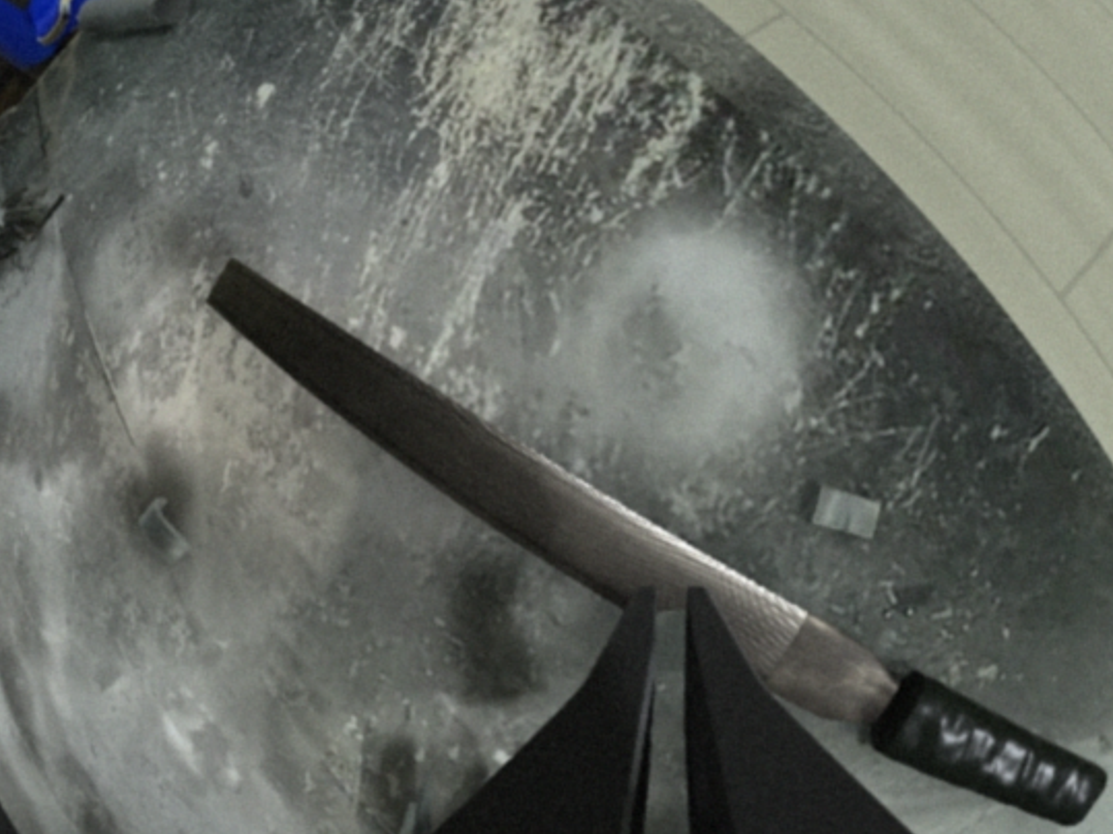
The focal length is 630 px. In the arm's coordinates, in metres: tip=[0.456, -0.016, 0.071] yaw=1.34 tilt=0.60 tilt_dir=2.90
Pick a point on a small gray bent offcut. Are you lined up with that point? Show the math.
Small gray bent offcut: pixel (164, 535)
Spot straight below the gripper: (667, 571)
Gap right in the picture: about -0.158 m
Gap up in the picture: about -0.002 m
Picture right, in the arm's axes = (cos(yaw), sin(yaw)) = (cos(1.34), sin(1.34)) = (0.229, 0.973)
Picture up, in the arm's axes = (-sin(yaw), cos(yaw)) = (-0.973, 0.229)
Move = gap right * picture right + gap up * picture up = -0.158 * (0.229, 0.973) + (-0.002) * (-0.973, 0.229) = (-0.034, -0.154) m
Goal = tip + move = (0.456, -0.016) + (-0.034, -0.154) = (0.422, -0.170) m
Distance to move = sqrt((-0.034)^2 + (-0.154)^2) = 0.158 m
Lined up (within 0.02 m)? 0.158 >= 0.02, so no
